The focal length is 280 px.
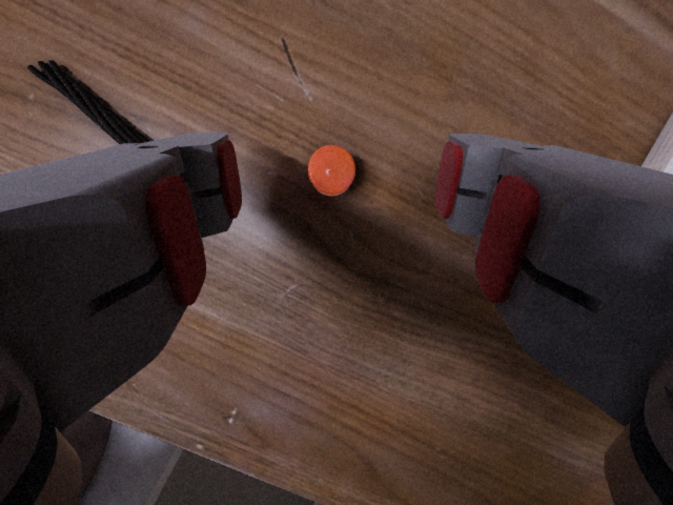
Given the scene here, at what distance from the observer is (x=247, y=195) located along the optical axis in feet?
0.587

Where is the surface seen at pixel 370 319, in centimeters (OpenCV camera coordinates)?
(2.4, 4.7, 19.5)

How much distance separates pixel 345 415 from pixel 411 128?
0.672ft

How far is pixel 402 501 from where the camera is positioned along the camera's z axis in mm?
222

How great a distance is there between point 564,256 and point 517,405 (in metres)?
0.216

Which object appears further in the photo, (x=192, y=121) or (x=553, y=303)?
(x=192, y=121)

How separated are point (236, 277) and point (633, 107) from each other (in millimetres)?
276

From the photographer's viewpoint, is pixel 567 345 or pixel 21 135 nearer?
pixel 567 345

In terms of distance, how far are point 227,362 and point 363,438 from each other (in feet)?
0.383

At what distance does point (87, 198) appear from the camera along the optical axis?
0.044 m

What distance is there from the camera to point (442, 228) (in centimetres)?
18.5

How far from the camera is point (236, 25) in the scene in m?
0.162

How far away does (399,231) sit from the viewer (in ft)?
0.606

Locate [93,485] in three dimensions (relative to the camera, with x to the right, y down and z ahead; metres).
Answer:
(-0.306, 0.293, 0.350)

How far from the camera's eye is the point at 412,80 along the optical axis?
0.169 metres

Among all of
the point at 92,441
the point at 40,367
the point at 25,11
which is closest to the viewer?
the point at 40,367

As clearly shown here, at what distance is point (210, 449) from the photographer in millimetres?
210
